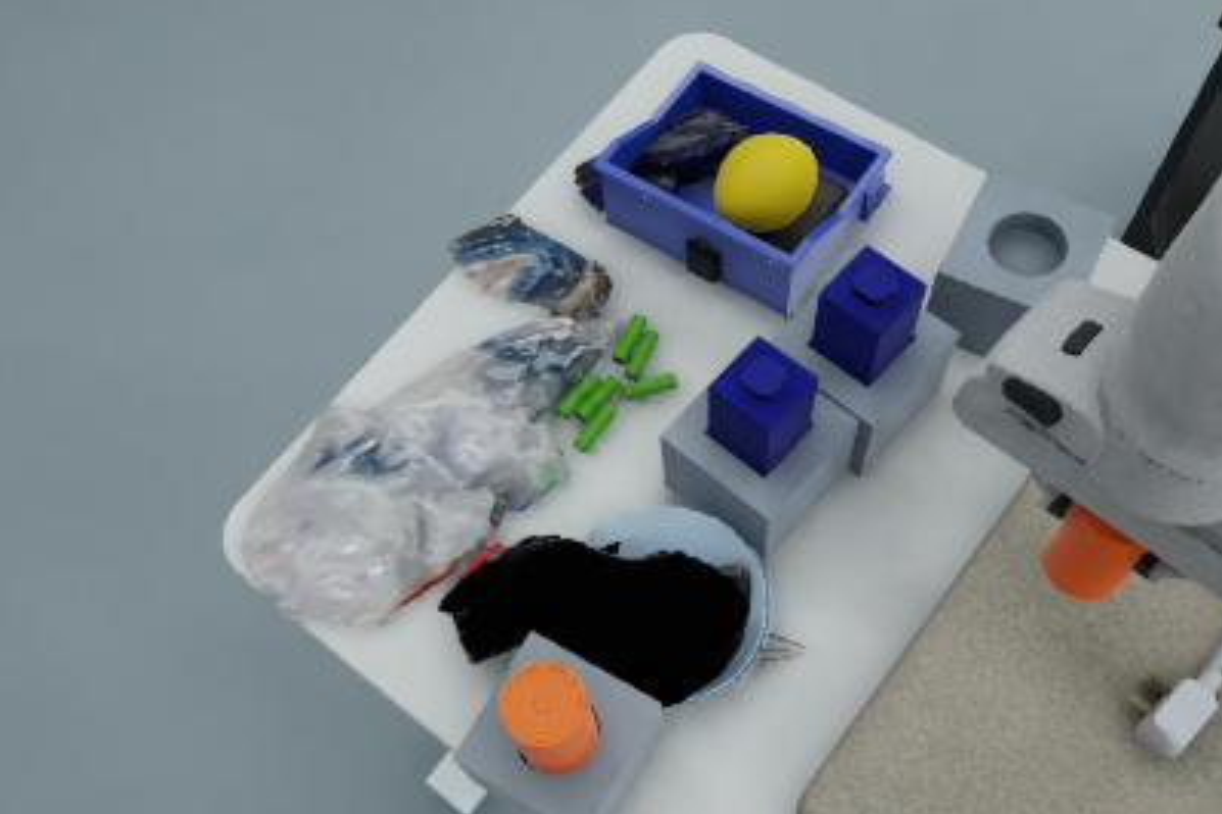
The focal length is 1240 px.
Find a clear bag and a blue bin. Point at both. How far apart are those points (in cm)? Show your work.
Clear bag: at (362, 546), depth ≈ 87.2 cm
Blue bin: at (647, 203), depth ≈ 91.6 cm
Gap across the image ≈ 32.4 cm
Depth gap = 91.6 - 87.2 = 4.4 cm
Straight-line distance = sqrt(gap across the image^2 + depth gap^2) = sqrt(32.4^2 + 4.4^2) = 32.7 cm
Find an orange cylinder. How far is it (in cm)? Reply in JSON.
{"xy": [555, 723], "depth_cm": 67.4}
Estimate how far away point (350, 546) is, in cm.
87.2
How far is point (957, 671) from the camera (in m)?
0.761
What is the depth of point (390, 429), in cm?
91.3
